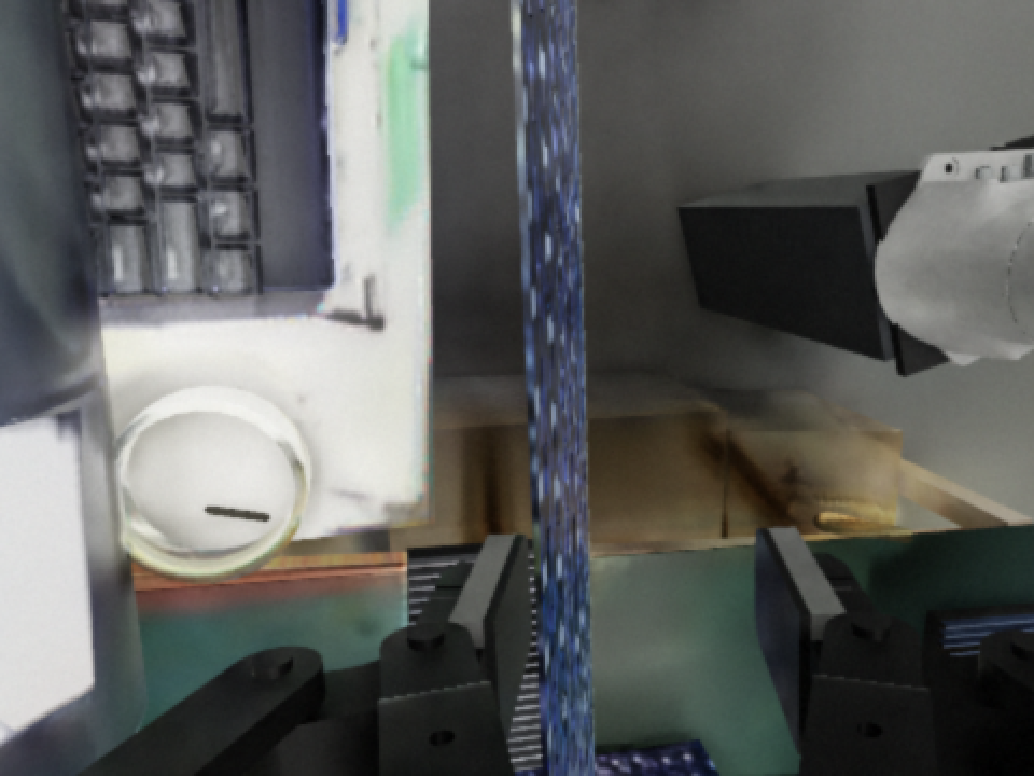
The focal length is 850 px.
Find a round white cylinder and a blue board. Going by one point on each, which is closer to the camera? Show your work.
Round white cylinder: pixel (179, 561), depth ≈ 37.2 cm
Blue board: pixel (565, 589), depth ≈ 23.0 cm
Depths: 23.0 < 37.2
Answer: blue board
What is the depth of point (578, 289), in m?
0.273
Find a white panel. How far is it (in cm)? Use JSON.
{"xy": [33, 561], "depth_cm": 25.4}
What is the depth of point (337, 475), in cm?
40.2
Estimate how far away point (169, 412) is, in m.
0.350
